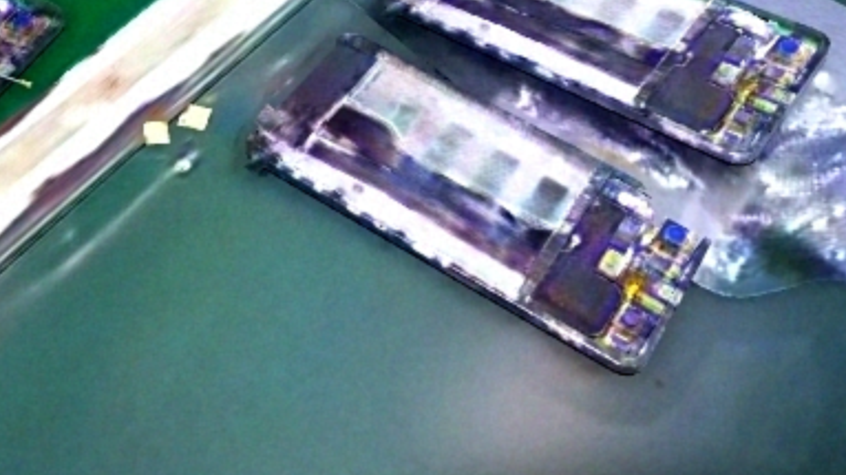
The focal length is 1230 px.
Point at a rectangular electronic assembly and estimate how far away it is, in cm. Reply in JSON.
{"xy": [593, 294], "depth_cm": 42.7}
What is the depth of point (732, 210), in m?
0.451
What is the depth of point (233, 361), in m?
0.410
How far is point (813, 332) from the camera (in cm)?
43.2
